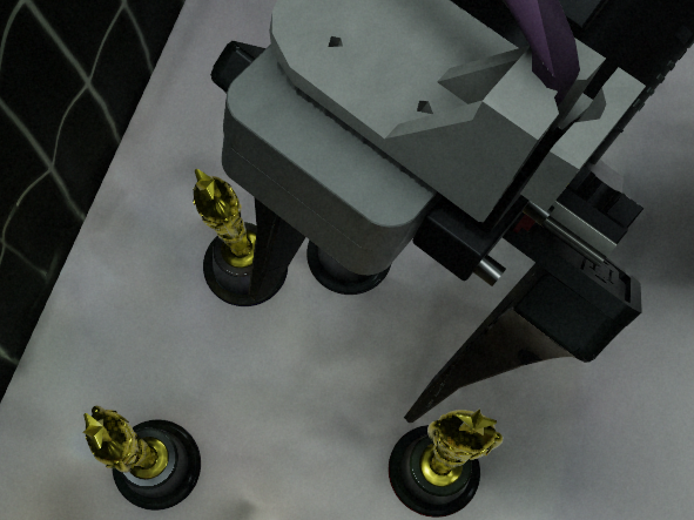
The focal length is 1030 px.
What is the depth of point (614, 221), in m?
0.230
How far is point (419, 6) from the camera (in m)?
0.191
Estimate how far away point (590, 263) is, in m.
0.243
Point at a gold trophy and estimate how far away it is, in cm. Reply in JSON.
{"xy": [456, 440], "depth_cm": 45.2}
